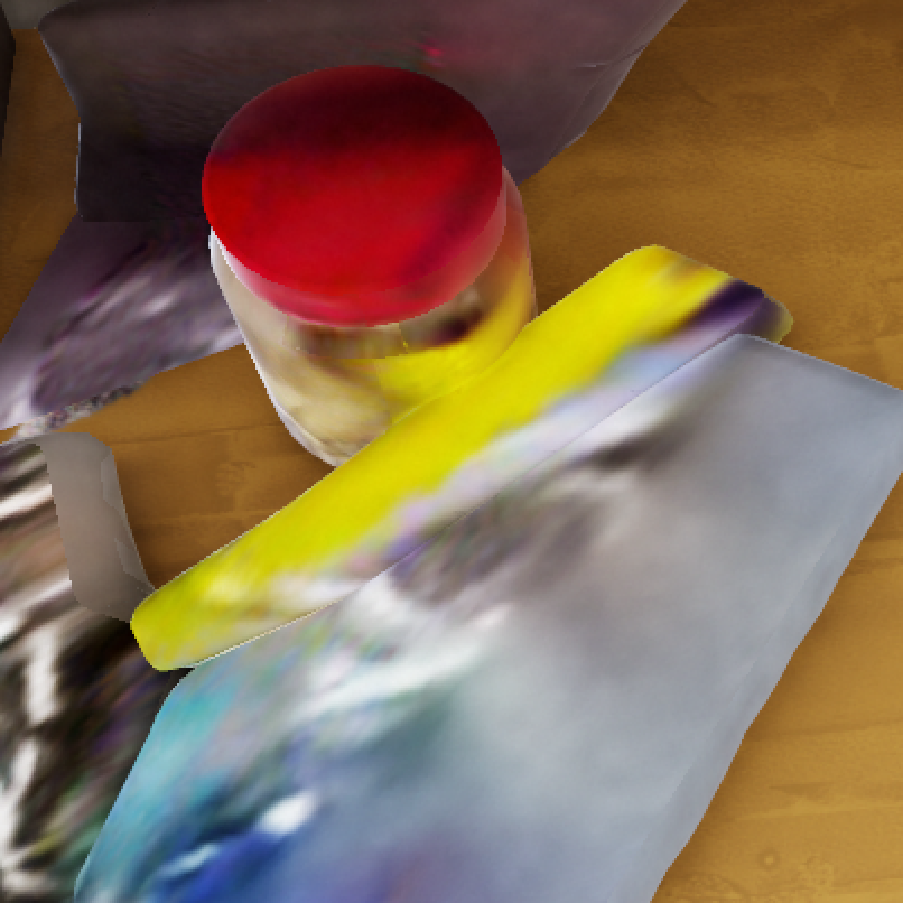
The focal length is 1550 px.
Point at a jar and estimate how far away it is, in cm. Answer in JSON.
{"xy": [366, 299], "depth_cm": 55.4}
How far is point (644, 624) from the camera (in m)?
0.564
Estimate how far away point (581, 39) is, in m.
0.681
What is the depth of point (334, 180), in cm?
57.5
